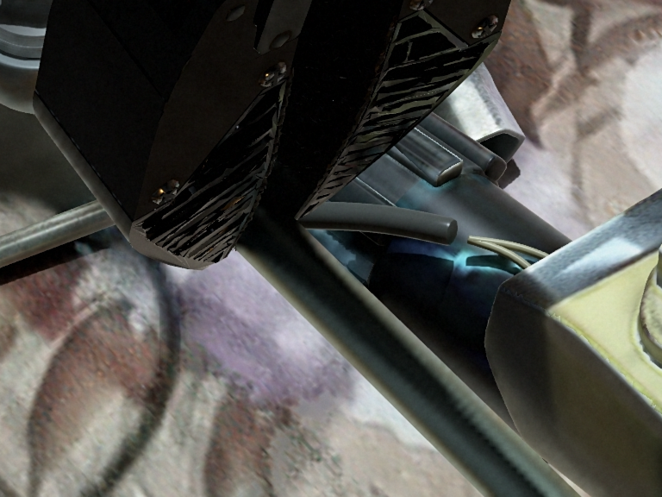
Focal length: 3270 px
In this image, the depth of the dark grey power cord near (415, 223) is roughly 60.7 cm.
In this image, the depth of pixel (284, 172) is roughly 52.4 cm.
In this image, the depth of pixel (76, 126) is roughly 47.8 cm.
